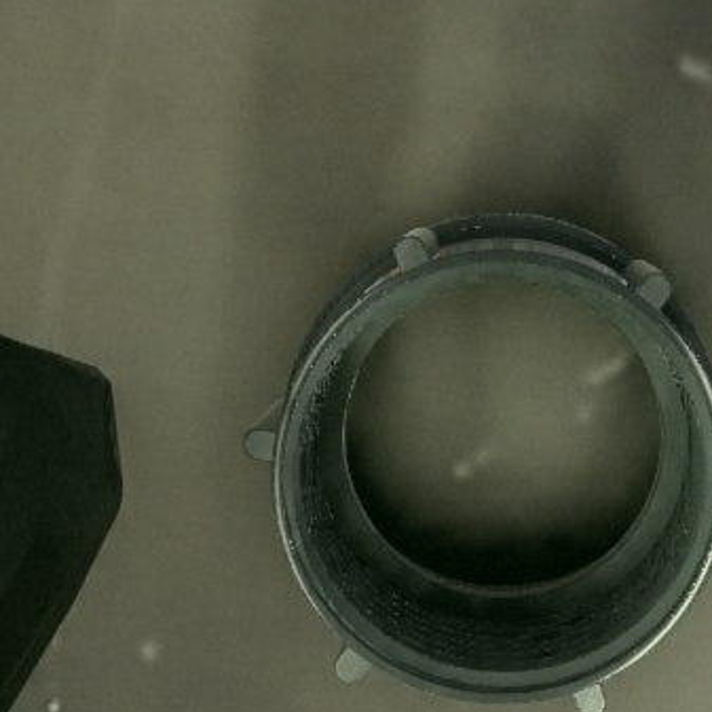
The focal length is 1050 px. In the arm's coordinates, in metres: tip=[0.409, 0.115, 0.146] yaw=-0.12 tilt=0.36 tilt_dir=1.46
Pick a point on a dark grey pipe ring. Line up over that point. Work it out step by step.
Dark grey pipe ring: pixel (588, 628)
Going straight down, the gripper lands at: (525, 294)
Error right in the image: about 0.007 m
Error up in the image: about -0.037 m
Image right, in the arm's axes = (cos(yaw), sin(yaw)) = (cos(-0.12), sin(-0.12)) = (0.993, -0.120)
Image up, in the arm's axes = (-sin(yaw), cos(yaw)) = (0.120, 0.993)
Move = error right * image right + error up * image up = 0.007 * (0.993, -0.120) + (-0.037) * (0.120, 0.993) = (0.003, -0.038) m
Target = tip + move = (0.409, 0.115) + (0.003, -0.038) = (0.412, 0.077) m
Distance to move = sqrt(0.003^2 + (-0.038)^2) = 0.038 m
Lined up before moving (within 0.02 m)? 0.038 >= 0.02, so no
